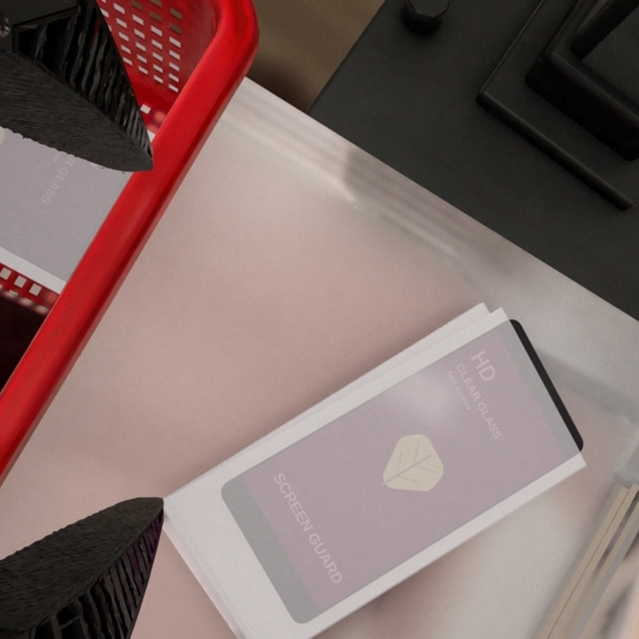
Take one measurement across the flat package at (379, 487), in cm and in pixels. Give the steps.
Real size ≈ 17.5 cm
Endpoints: (217, 581), (547, 391)
Size in pixels = sqrt((547 - 217)^2 + (581 - 391)^2) = 381 px
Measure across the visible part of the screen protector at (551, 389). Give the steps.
Real size ≈ 7.1 cm
Endpoints: (513, 319), (582, 447)
Size in pixels = sqrt((582 - 513)^2 + (447 - 319)^2) = 145 px
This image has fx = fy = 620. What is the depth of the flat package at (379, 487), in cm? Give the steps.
Distance from the camera = focal length * real size / size in pixels = 620 * 17.5 / 381 = 28.5 cm
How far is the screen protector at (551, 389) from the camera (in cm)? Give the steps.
Distance from the camera = focal length * real size / size in pixels = 620 * 7.1 / 145 = 30.4 cm
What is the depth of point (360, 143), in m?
0.781
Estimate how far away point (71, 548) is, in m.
0.142
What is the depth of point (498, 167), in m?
0.806
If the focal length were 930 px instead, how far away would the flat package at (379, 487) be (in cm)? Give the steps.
Distance from the camera = focal length * real size / size in pixels = 930 * 17.5 / 381 = 42.7 cm
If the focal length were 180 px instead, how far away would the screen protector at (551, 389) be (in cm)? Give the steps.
Distance from the camera = focal length * real size / size in pixels = 180 * 7.1 / 145 = 8.8 cm
